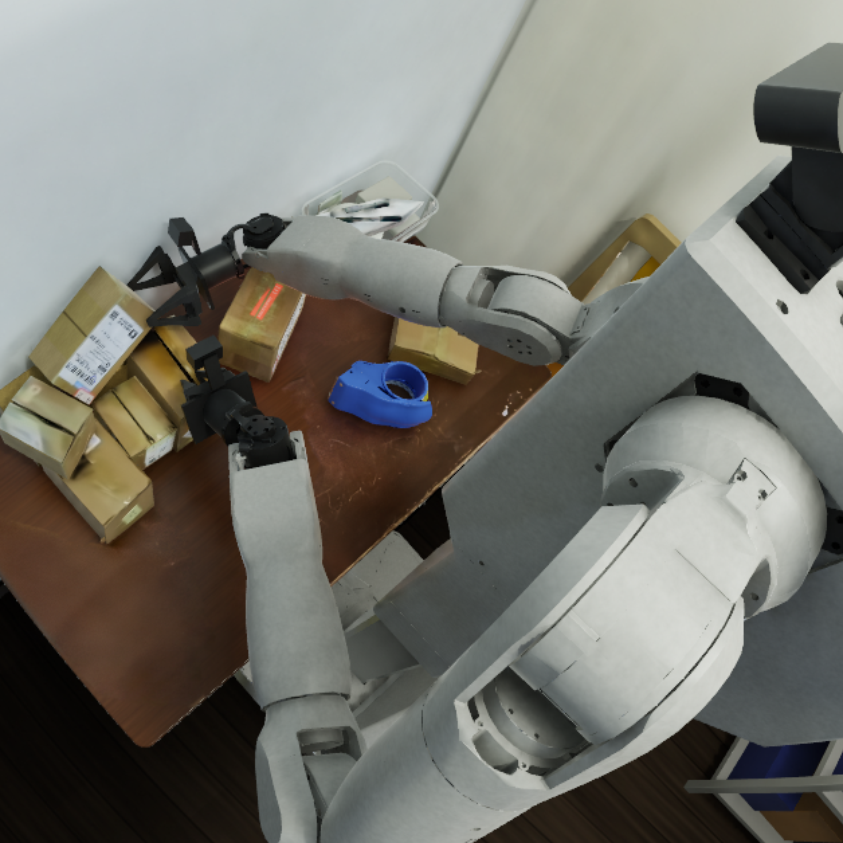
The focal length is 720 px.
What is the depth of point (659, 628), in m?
0.328
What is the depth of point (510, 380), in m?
1.335
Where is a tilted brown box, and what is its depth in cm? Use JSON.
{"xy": [101, 341], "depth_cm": 97.3}
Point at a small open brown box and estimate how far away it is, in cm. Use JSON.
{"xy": [38, 430], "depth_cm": 92.3}
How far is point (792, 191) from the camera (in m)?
0.341
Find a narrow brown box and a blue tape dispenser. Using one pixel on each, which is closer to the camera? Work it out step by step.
Narrow brown box: at (152, 436), depth ~ 102.4 cm
Blue tape dispenser: at (361, 393), depth ~ 116.9 cm
Comparison: 102.4 < 116.9
Closer: narrow brown box
